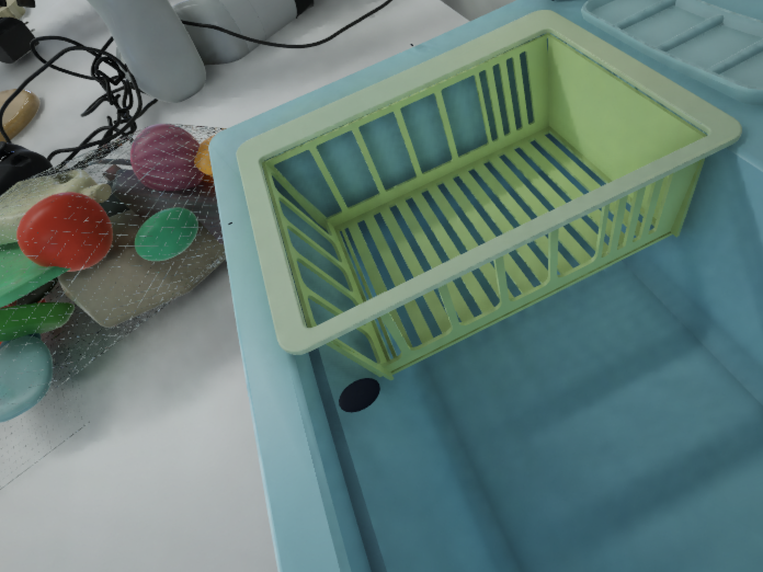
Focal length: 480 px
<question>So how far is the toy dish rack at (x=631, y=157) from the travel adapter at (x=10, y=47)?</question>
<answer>Roughly 0.922 m.</answer>
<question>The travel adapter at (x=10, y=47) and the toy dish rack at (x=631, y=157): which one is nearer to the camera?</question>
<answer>The toy dish rack.</answer>
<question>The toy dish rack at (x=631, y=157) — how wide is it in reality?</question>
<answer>Roughly 0.182 m.</answer>
